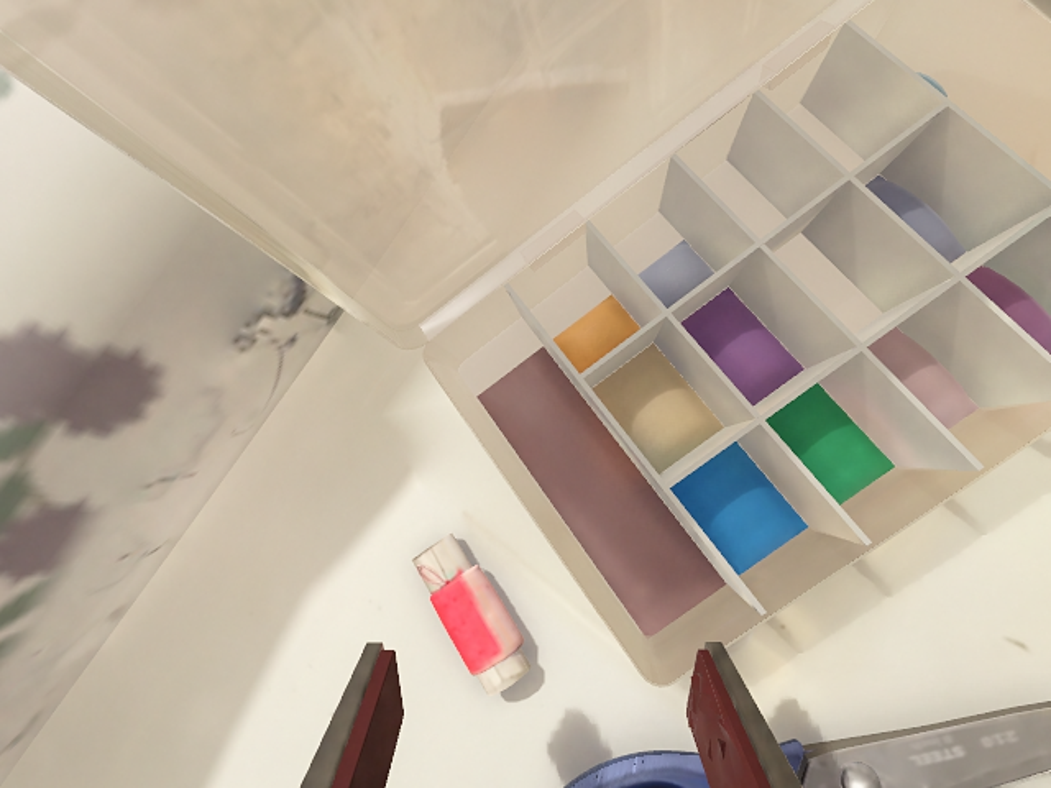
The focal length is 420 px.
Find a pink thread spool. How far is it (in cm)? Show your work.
Location: (496, 672)
Edge pixels: (431, 546), (513, 683)
Size in the image = √((513 - 431)² + (683 - 546)²) = 160 px
Real size ≈ 5.1 cm
Depth = focal length × real size / size in the image = 420 × 5.1 / 160 = 13.4 cm
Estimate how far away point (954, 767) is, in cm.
11.3
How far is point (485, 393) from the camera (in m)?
0.16
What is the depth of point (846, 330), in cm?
11.4
